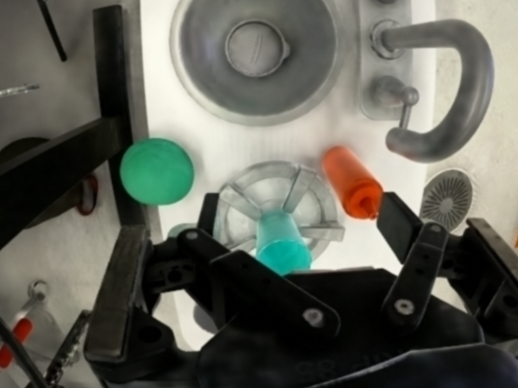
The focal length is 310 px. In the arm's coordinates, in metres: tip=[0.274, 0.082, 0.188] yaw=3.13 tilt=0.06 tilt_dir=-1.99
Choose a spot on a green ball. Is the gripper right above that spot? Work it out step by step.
Green ball: at (145, 168)
Where the gripper would land: (273, 141)
Gap right in the picture ≈ -0.110 m
Gap up in the picture ≈ -0.009 m
Picture right, in the arm's axes = (cos(yaw), sin(yaw)) = (cos(3.13), sin(3.13)) = (-1.000, 0.012)
Picture up, in the arm's axes = (-sin(yaw), cos(yaw)) = (-0.012, -1.000)
Move = gap right × picture right + gap up × picture up = -0.110 × (-1.000, 0.012) + (-0.009) × (-0.012, -1.000) = (0.110, 0.008) m
New position = tip + move = (0.274, 0.082) + (0.110, 0.008) = (0.384, 0.090) m
Length of the move = √(0.110² + 0.008²) = 0.110 m
Lined up (within 0.02 m)? 0.110 ≥ 0.02, so no
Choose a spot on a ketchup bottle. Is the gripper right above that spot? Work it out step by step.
Ketchup bottle: at (344, 162)
Where the gripper would land: (273, 141)
Gap right in the picture ≈ 0.058 m
Gap up in the picture ≈ -0.007 m
Picture right, in the arm's axes = (cos(yaw), sin(yaw)) = (cos(3.13), sin(3.13)) = (-1.000, 0.012)
Picture up, in the arm's axes = (-sin(yaw), cos(yaw)) = (-0.012, -1.000)
Move = gap right × picture right + gap up × picture up = 0.058 × (-1.000, 0.012) + (-0.007) × (-0.012, -1.000) = (-0.058, 0.008) m
New position = tip + move = (0.274, 0.082) + (-0.058, 0.008) = (0.216, 0.090) m
Length of the move = √((-0.058)² + 0.008²) = 0.059 m
Lined up (within 0.02 m)? 0.059 ≥ 0.02, so no
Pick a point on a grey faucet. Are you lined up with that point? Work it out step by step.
Grey faucet: at (448, 31)
Where the gripper would land: (273, 141)
Gap right in the picture ≈ 0.095 m
Gap up in the picture ≈ 0.101 m
Picture right, in the arm's axes = (cos(yaw), sin(yaw)) = (cos(3.13), sin(3.13)) = (-1.000, 0.012)
Picture up, in the arm's axes = (-sin(yaw), cos(yaw)) = (-0.012, -1.000)
Move = gap right × picture right + gap up × picture up = 0.095 × (-1.000, 0.012) + 0.101 × (-0.012, -1.000) = (-0.096, -0.100) m
New position = tip + move = (0.274, 0.082) + (-0.096, -0.100) = (0.178, -0.018) m
Length of the move = √((-0.096)² + (-0.100)²) = 0.139 m
Lined up (within 0.02 m)? 0.139 ≥ 0.02, so no
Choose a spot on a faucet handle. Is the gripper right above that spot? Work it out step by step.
Faucet handle: at (392, 86)
Where the gripper would land: (273, 141)
Gap right in the picture ≈ 0.099 m
Gap up in the picture ≈ 0.060 m
Picture right, in the arm's axes = (cos(yaw), sin(yaw)) = (cos(3.13), sin(3.13)) = (-1.000, 0.012)
Picture up, in the arm's axes = (-sin(yaw), cos(yaw)) = (-0.012, -1.000)
Move = gap right × picture right + gap up × picture up = 0.099 × (-1.000, 0.012) + 0.060 × (-0.012, -1.000) = (-0.100, -0.059) m
New position = tip + move = (0.274, 0.082) + (-0.100, -0.059) = (0.174, 0.023) m
Length of the move = √((-0.100)² + (-0.059)²) = 0.116 m
Lined up (within 0.02 m)? 0.116 ≥ 0.02, so no
